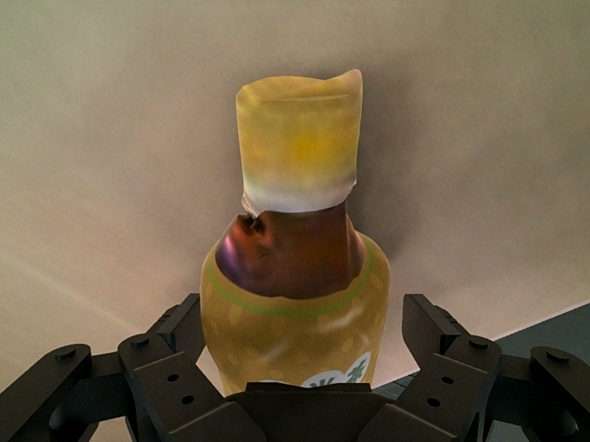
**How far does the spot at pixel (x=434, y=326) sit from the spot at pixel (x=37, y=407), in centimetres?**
11.0 centimetres

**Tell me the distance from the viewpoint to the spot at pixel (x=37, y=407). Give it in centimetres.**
7.1 centimetres

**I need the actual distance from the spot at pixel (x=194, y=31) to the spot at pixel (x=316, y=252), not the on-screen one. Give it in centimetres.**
7.8 centimetres

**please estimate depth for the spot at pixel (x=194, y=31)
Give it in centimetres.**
9.9 centimetres

